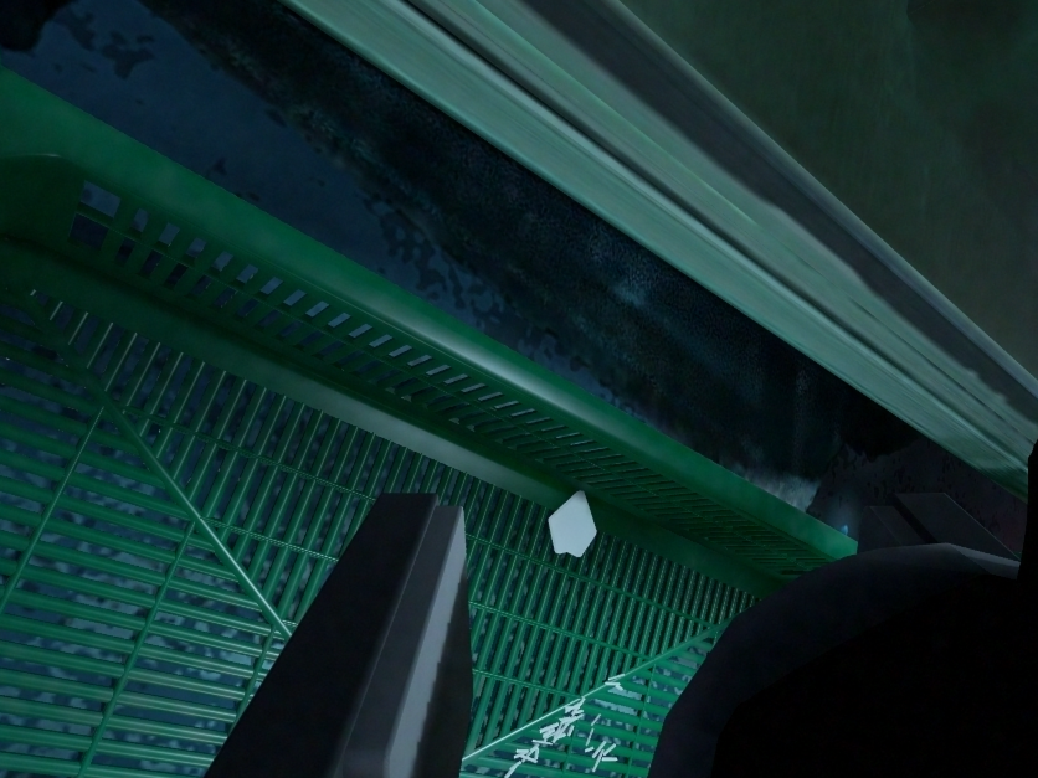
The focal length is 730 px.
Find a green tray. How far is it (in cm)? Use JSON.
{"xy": [31, 181], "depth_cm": 16.9}
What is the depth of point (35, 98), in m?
0.158
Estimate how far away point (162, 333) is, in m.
0.221
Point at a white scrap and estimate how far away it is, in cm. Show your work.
Pixel: (565, 536)
Opposite edges: (564, 503), (580, 556)
Size in the image = √((580 − 564)² + (556 − 503)²) = 55 px
True size ≈ 2.4 cm
Depth = focal length × true size ÷ size in the image = 730 × 2.4 ÷ 55 = 31.9 cm
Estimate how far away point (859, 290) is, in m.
0.216
